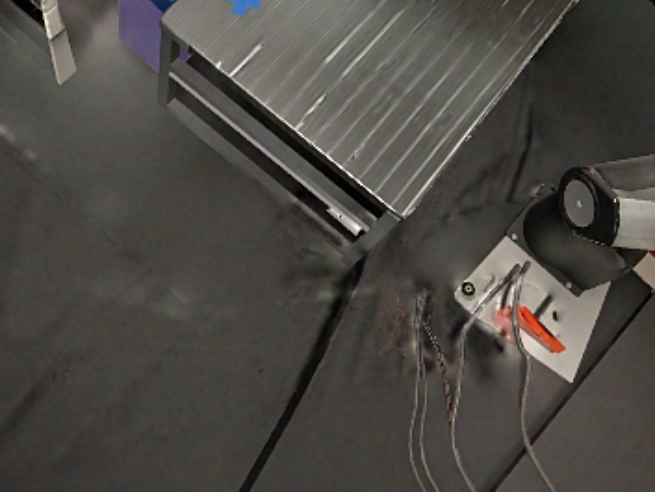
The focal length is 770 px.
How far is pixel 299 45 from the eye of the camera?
0.61 m

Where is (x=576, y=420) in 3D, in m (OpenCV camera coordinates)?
(0.230, 0.160, 0.752)

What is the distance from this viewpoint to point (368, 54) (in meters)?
0.62

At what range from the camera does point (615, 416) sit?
762 millimetres

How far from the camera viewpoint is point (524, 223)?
2.574 ft

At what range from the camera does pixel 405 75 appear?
626 millimetres

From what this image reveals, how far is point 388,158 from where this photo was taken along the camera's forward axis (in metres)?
0.60

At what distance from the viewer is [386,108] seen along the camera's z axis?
2.013ft

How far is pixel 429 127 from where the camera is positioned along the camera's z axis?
61.8 centimetres

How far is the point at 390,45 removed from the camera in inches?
24.84
